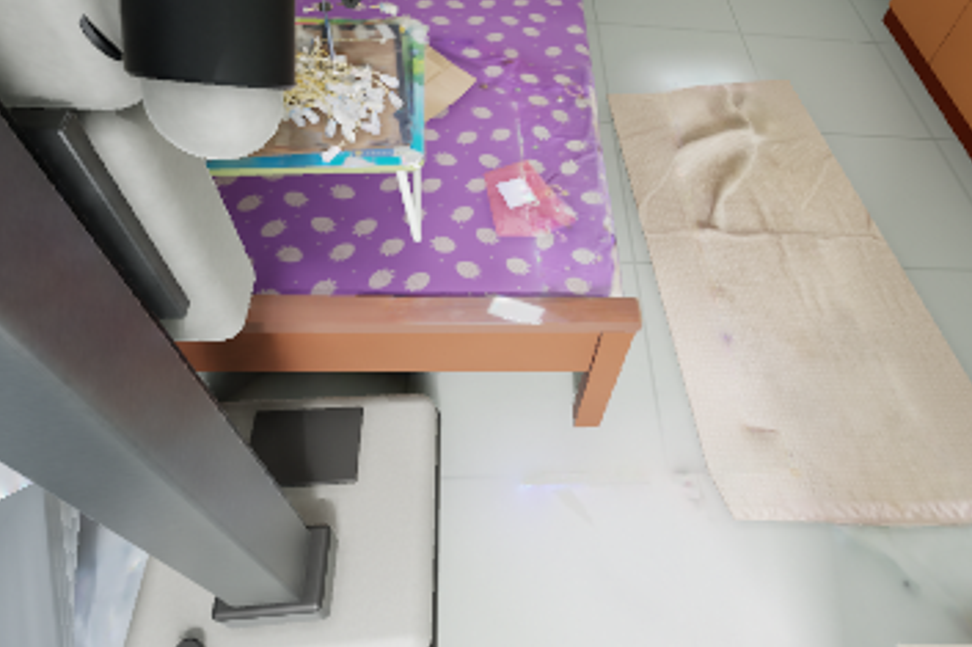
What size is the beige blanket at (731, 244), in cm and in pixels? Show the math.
True span ≈ 148.1 cm
Edges: (641, 93), (897, 525)
Span in the image = √((897 − 641)² + (525 − 93)²) = 502 px
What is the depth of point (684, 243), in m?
1.849
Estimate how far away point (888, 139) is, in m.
2.305
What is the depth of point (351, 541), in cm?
110.8
